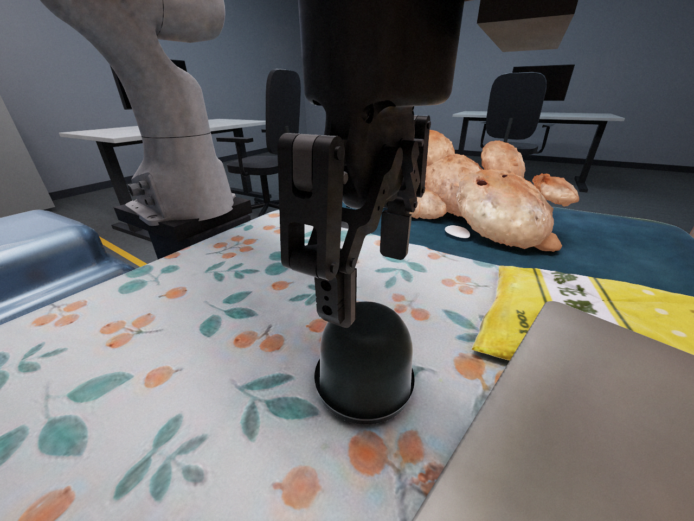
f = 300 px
### Which is nearest the camera out of the spot at pixel (619, 501) and the brown teddy bear at (504, 199)?
[1] the brown teddy bear at (504, 199)
[2] the spot at pixel (619, 501)
[2]

### Depth reading at the spot at pixel (348, 62)?
[1] 2.7 cm
[2] 5.7 cm
[3] 12.3 cm
[3]

### The spot at pixel (448, 351) is how far from the camera?
[1] 61.8 cm
[2] 29.7 cm
[2]

### Depth to the spot at pixel (422, 47), please.
[1] 3.9 cm
[2] 21.2 cm
[3] 6.9 cm
[4] 12.1 cm
[4]

### Measure the brown teddy bear at (504, 199) to the spot at pixel (422, 47), straight line.
[1] 22.0 cm
[2] 41.7 cm
[2]

